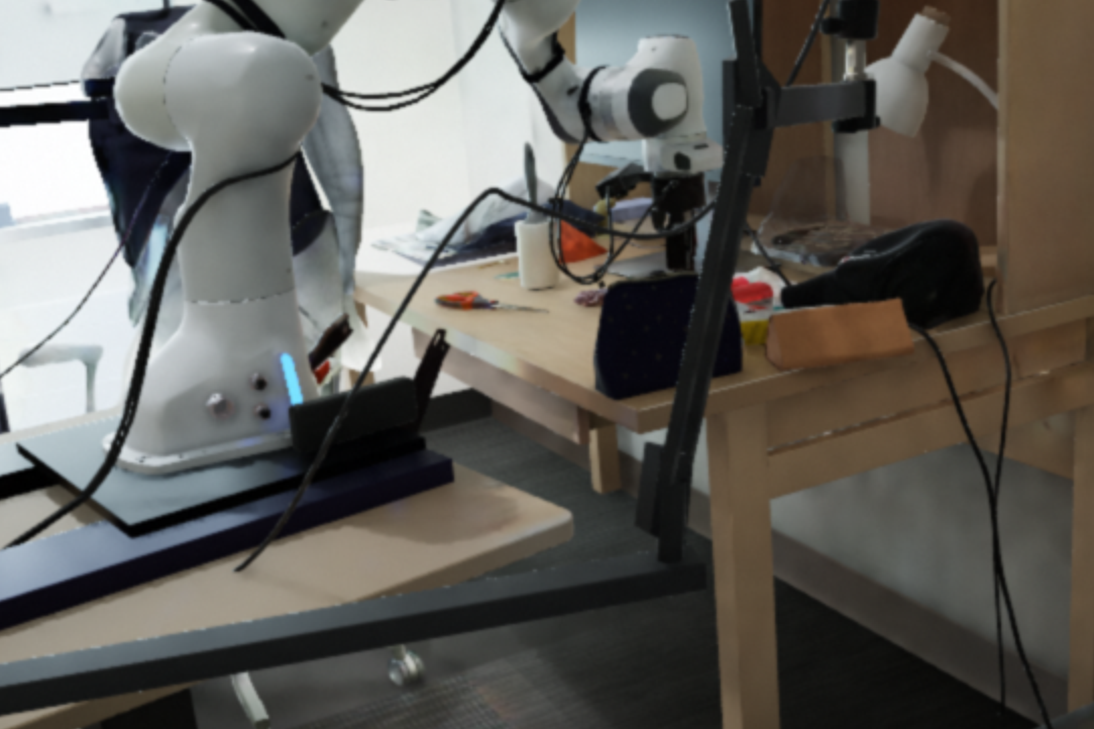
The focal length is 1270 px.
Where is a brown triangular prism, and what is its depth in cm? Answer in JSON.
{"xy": [887, 320], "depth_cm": 151.7}
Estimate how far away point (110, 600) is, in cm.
101.4
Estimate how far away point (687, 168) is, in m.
1.678
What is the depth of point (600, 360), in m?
1.462
